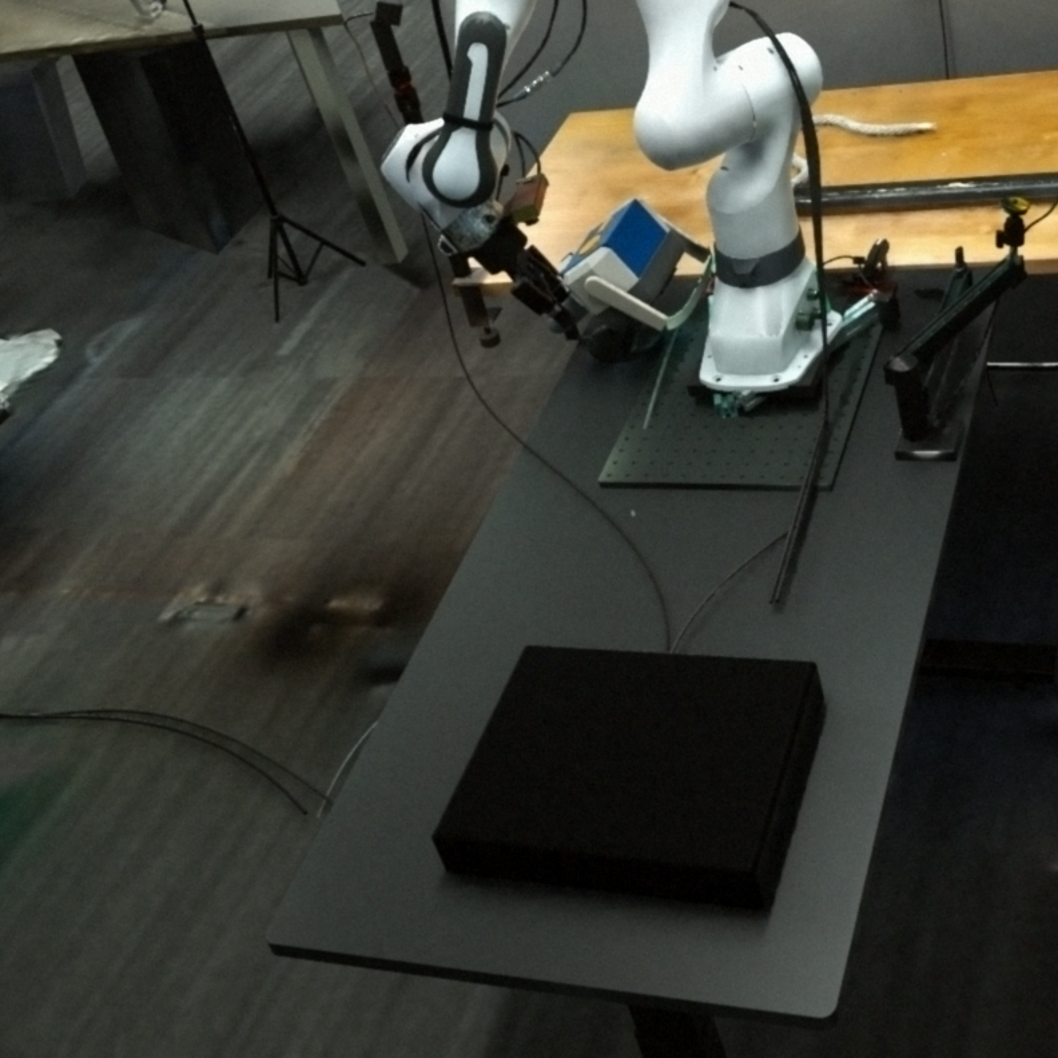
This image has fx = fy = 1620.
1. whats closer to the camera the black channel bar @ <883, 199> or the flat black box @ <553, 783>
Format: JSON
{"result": "flat black box"}
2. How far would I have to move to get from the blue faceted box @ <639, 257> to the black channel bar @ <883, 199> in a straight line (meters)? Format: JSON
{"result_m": 0.52}
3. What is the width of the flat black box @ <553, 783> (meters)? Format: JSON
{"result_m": 0.33}
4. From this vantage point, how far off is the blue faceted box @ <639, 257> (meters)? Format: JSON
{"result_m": 2.14}
